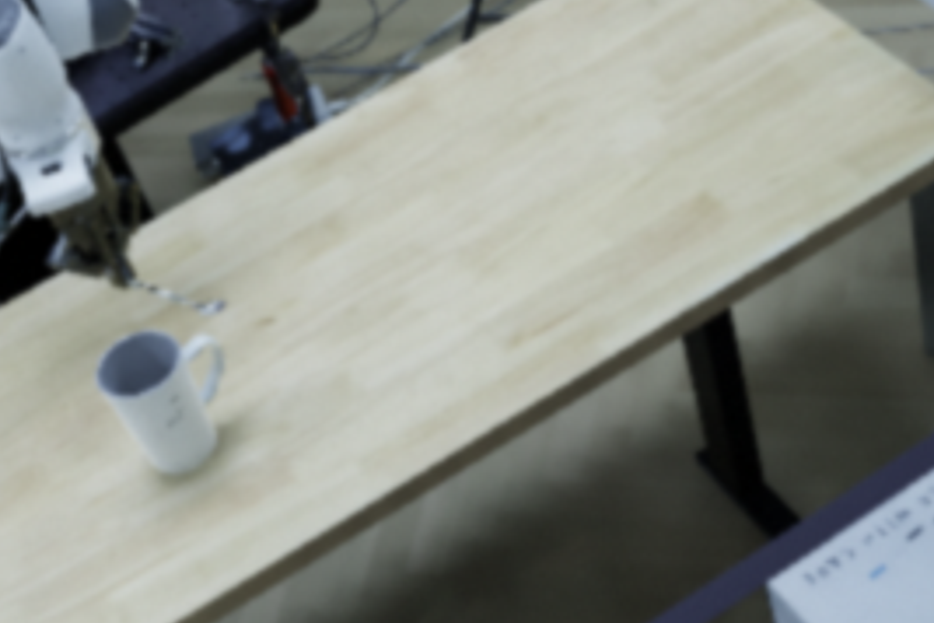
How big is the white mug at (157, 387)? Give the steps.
Physical size ~ 12.4 cm
Endpoints: (150, 459), (163, 332)
Size in the image = sqrt((163 - 150)**2 + (459 - 332)**2) = 128 px
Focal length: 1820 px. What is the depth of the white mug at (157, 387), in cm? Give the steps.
Distance from the camera = focal length * physical size / size in the image = 1820 * 12.4 / 128 = 176.3 cm
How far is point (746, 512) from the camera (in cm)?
236.9
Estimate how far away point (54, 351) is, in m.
1.938
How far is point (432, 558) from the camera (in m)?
2.467
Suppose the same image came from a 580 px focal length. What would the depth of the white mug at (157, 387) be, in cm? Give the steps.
Distance from the camera = focal length * physical size / size in the image = 580 * 12.4 / 128 = 56.2 cm
